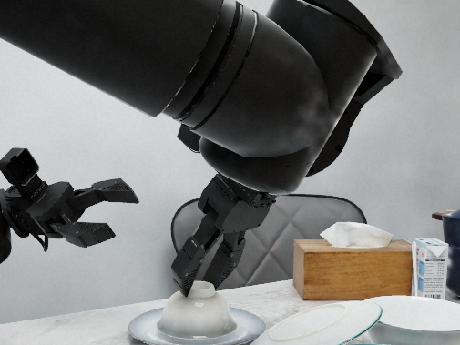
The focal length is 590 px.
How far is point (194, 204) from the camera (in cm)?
147.8
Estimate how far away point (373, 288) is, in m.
1.056
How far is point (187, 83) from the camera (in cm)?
30.9
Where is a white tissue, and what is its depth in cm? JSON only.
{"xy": [350, 233], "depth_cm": 110.7}
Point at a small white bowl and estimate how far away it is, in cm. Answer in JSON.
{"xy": [203, 300], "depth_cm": 84.2}
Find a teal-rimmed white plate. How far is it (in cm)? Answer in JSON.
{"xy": [307, 330], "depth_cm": 74.9}
